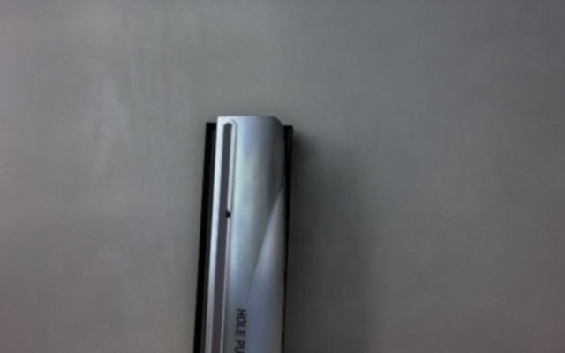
how far point (372,191) from point (297,71)
(in centimeters) Digits only.
9.8
If I'm looking through this camera, how far away is point (290,151)? (in centimeters) Digits only.
21.5
Estimate depth: point (297,71). (in centimeters) Digits only.
23.3
what depth is point (372,191) at
(in centimeters) Digits only.
22.8
Measure point (173,255) to point (366,200), straight line. (in centimeters) Digits only.
13.6
